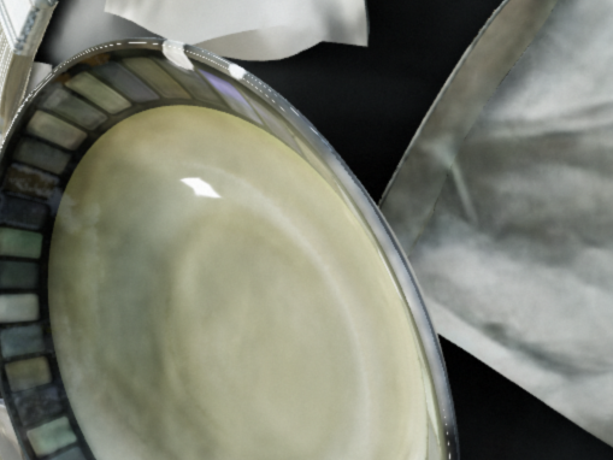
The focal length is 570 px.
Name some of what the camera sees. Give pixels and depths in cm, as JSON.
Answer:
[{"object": "paint brush", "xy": [3, 53], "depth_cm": 27.2}, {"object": "bowl", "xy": [176, 444], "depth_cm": 22.1}]

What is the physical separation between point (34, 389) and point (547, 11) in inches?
9.25

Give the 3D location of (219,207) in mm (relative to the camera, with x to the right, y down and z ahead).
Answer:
(-29, -8, 191)

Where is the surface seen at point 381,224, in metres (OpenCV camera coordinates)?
(0.013, -0.001, 0.102)

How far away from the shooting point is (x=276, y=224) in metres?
0.177

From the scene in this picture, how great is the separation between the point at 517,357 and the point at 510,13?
9.1cm

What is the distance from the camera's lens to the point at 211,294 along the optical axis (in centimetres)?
20.2

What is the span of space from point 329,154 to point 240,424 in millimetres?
134

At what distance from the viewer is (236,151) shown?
0.169m

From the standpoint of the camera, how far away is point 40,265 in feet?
0.709

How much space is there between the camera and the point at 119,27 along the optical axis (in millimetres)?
233

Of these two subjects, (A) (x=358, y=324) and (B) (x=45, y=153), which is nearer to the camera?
(A) (x=358, y=324)

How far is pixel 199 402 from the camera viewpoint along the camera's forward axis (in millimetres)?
216

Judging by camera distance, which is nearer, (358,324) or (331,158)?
(331,158)

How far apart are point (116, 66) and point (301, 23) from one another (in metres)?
0.053

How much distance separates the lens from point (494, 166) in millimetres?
143

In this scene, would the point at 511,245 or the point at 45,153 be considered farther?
the point at 45,153

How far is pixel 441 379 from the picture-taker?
0.098 metres
